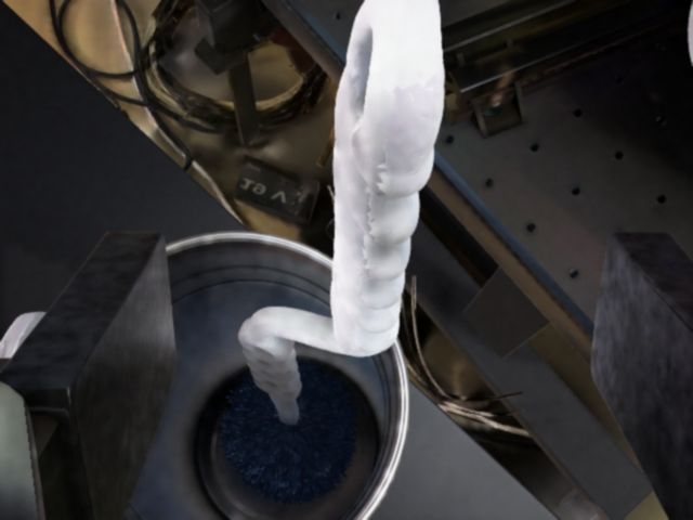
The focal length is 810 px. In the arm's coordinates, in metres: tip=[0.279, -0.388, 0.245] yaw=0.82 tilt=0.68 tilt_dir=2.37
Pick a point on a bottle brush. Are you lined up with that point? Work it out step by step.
Bottle brush: at (282, 440)
Where the gripper would land, going straight down: (349, 423)
Gap right in the image ≈ -0.027 m
Gap up in the image ≈ -0.008 m
Image right, in the arm's axes = (cos(yaw), sin(yaw)) = (cos(0.82), sin(0.82)) = (0.682, 0.731)
Image up, in the arm's axes = (-sin(yaw), cos(yaw)) = (-0.731, 0.682)
Move = gap right × image right + gap up × image up = -0.027 × (0.682, 0.731) + (-0.008) × (-0.731, 0.682) = (-0.013, -0.025) m
Goal = tip + move = (0.279, -0.388) + (-0.013, -0.025) = (0.266, -0.413) m
Length of the move = √((-0.013)² + (-0.025)²) = 0.028 m
Lined up (within 0.02 m)? 0.028 ≥ 0.02, so no
